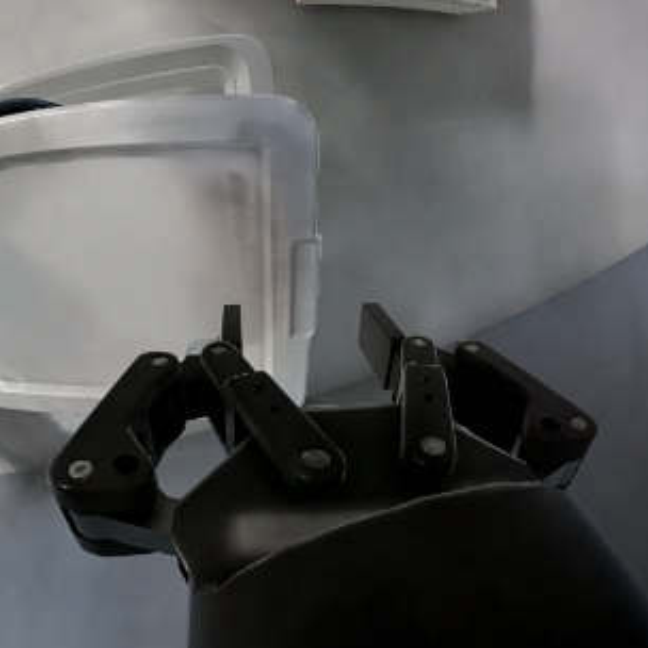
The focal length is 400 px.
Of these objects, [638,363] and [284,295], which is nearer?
[284,295]

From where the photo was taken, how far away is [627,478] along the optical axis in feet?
0.801

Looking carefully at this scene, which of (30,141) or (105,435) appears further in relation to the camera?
(30,141)

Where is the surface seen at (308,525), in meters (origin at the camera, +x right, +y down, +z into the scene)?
(-0.002, 0.037, 0.068)

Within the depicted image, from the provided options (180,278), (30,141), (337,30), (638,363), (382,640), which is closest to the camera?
(382,640)

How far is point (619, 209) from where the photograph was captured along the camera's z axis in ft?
1.246

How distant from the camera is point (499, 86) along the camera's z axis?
11.12 inches

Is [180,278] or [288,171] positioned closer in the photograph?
[288,171]

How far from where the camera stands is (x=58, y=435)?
420 mm

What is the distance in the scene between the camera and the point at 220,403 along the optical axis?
12.1cm

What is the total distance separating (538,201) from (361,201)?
0.193 m

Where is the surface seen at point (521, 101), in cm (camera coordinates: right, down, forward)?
(18.9, -19.2, 29.3)

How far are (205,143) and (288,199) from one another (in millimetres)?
48

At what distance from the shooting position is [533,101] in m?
0.294

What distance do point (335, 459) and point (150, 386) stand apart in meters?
0.055

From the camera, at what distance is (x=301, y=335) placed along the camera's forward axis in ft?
0.775

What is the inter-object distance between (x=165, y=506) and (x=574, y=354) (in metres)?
0.407

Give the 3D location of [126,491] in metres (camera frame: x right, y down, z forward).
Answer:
(-0.037, 0.034, 0.067)

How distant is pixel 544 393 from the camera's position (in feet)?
0.350

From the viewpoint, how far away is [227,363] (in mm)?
112

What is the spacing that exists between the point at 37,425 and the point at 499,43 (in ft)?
2.161

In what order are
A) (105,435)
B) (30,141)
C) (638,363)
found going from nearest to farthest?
(105,435) → (30,141) → (638,363)

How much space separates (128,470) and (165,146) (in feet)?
0.488
